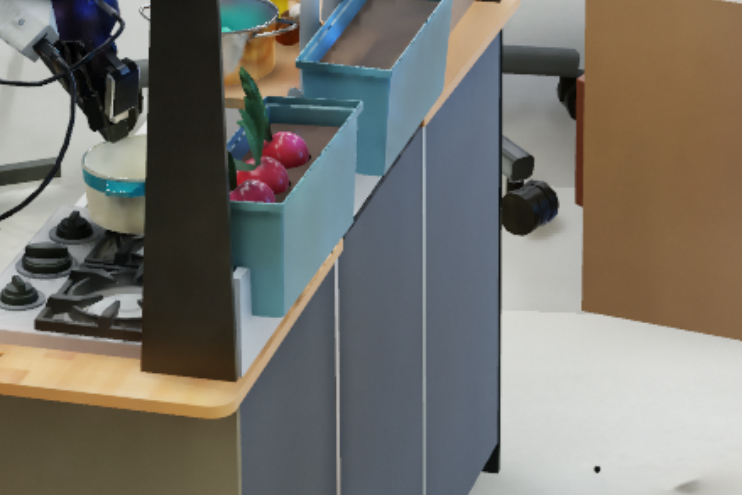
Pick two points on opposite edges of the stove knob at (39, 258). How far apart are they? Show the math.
Actual size ≈ 4.8 cm
Opposite edges: (21, 258), (72, 258)
Size in the image = 72 − 21 = 51 px
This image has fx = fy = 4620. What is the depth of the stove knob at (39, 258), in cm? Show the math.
Distance from the camera = focal length × actual size ÷ size in the image = 4620 × 4.8 ÷ 51 = 434.8 cm
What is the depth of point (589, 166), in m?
5.622
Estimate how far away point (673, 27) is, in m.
5.498
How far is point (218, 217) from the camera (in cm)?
412.8
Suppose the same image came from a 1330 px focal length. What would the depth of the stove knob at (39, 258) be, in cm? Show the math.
Distance from the camera = focal length × actual size ÷ size in the image = 1330 × 4.8 ÷ 51 = 125.2 cm
